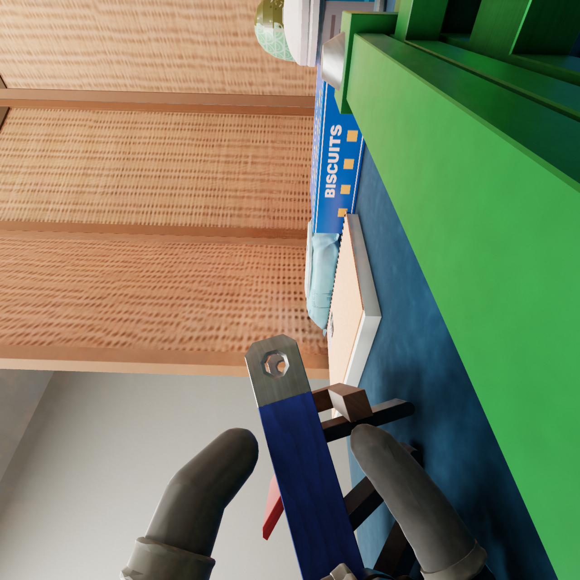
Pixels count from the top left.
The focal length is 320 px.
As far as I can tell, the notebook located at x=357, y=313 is 26.7 centimeters from the camera.
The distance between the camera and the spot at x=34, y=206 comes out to 93.1 centimeters.
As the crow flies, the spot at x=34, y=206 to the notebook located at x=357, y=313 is 106.8 centimeters.
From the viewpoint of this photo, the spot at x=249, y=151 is 100.3 centimeters away.
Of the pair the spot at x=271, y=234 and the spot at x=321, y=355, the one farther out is the spot at x=271, y=234.
